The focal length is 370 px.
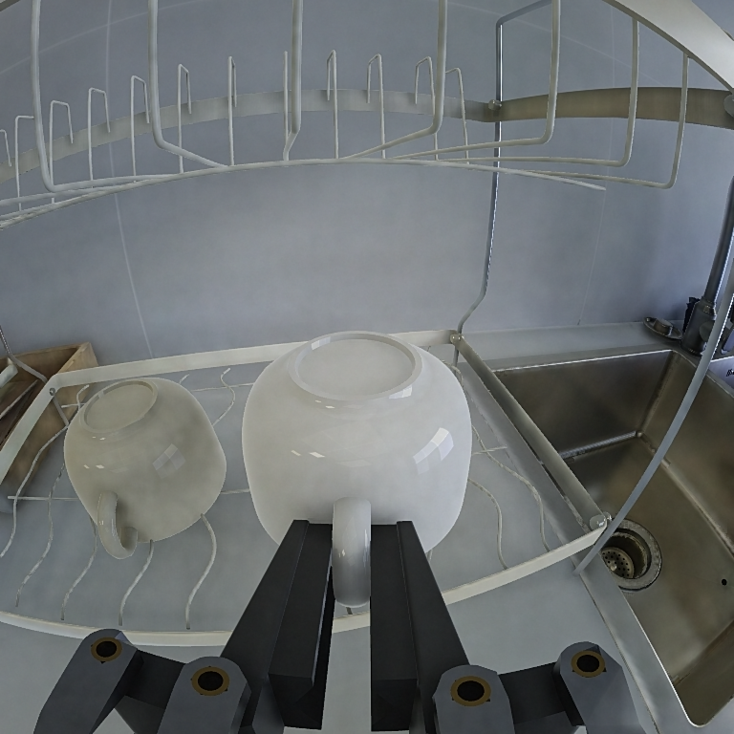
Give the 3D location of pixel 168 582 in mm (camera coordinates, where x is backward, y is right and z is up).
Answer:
(-180, -124, -135)

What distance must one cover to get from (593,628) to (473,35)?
52.4cm

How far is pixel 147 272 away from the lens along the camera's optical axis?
1.154 feet

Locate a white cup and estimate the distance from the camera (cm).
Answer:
(331, 405), 10.3 cm

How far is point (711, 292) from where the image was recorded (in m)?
0.376

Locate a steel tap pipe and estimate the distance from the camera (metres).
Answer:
[723,246], 0.338 metres

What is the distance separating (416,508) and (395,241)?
0.339m

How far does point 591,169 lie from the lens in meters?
0.371

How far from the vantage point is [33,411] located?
0.754 feet

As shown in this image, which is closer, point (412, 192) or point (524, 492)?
point (524, 492)

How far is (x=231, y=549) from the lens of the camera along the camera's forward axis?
20.8 cm

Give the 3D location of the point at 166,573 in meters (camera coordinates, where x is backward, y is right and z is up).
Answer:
(-0.185, -0.127, -0.132)

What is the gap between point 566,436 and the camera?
1.561 ft

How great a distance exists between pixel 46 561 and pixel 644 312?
2.730 ft

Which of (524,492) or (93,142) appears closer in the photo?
(93,142)

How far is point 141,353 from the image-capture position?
0.399 meters

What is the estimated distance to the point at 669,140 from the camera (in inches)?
13.82

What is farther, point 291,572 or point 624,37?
point 624,37

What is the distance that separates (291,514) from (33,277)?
0.466 m

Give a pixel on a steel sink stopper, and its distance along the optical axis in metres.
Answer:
(665, 330), 0.468 metres
